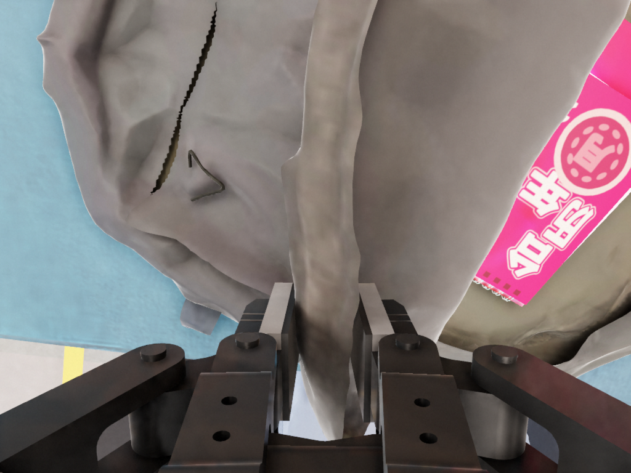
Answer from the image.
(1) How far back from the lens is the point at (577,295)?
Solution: 39.9 centimeters.
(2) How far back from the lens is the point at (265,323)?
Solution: 12.8 centimeters.
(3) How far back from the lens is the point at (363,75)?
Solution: 13.4 centimeters.
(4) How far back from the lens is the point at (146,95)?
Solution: 33.9 centimeters.
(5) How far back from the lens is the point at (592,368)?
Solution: 39.7 centimeters.
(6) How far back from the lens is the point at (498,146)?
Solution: 18.8 centimeters.
